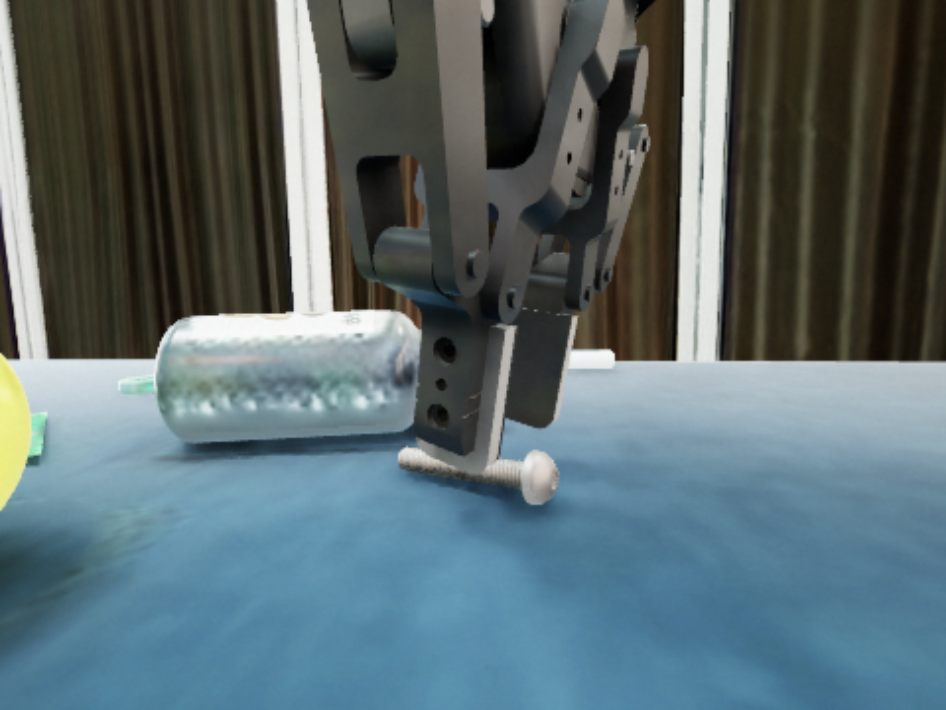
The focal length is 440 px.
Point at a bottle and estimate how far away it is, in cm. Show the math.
Position in the image: (355, 389)
Endpoints: (285, 313), (291, 437)
Span in the image = √((291 - 285)² + (437 - 313)²) = 124 px
True span ≈ 5.3 cm
Distance from the camera = focal length · true span / span in the image = 440 · 5.3 / 124 = 18.8 cm
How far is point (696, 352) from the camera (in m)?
0.602
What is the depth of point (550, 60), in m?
0.088
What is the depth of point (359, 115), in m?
0.072
